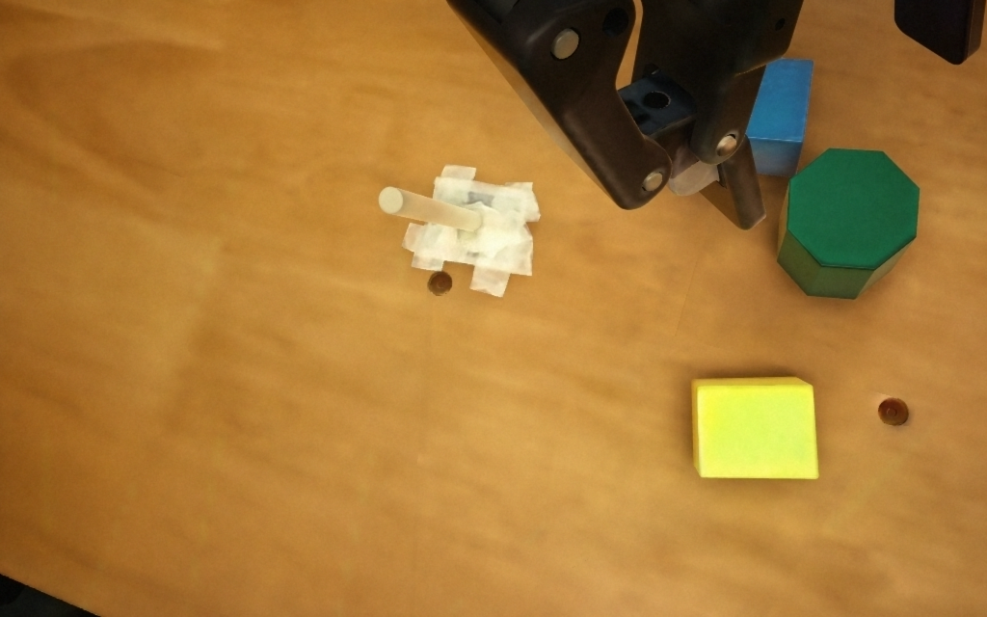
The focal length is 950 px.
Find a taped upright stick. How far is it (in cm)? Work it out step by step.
Location: (493, 247)
Endpoints: (448, 262), (472, 167)
Span in pixels = sqrt((472 - 448)**2 + (262 - 167)**2) = 98 px
True span ~ 3.7 cm
Depth = focal length * true span / span in pixels = 950 * 3.7 / 98 = 35.9 cm
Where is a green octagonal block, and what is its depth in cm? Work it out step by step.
Location: (875, 218)
Endpoints: (779, 218), (916, 229)
Span in pixels = sqrt((916 - 779)**2 + (229 - 218)**2) = 137 px
True span ~ 4.1 cm
Depth = focal length * true span / span in pixels = 950 * 4.1 / 137 = 28.4 cm
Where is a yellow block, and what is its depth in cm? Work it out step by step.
Location: (760, 415)
Endpoints: (693, 430), (815, 427)
Span in pixels = sqrt((815 - 693)**2 + (430 - 427)**2) = 122 px
True span ~ 3.6 cm
Depth = focal length * true span / span in pixels = 950 * 3.6 / 122 = 28.0 cm
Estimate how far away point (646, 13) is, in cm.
19.4
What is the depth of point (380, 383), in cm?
34.3
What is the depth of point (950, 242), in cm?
31.4
